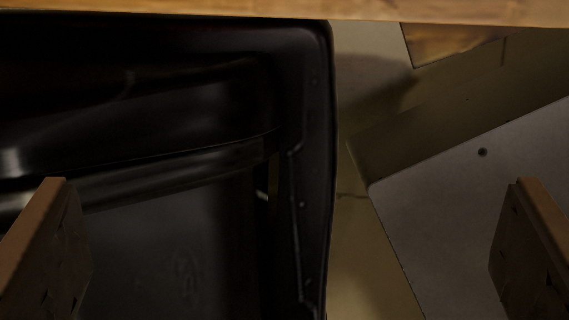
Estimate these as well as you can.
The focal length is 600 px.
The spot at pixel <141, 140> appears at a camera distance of 33 cm.
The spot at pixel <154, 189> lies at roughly 34 cm from the camera.
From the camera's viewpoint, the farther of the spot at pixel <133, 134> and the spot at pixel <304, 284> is the spot at pixel <304, 284>.
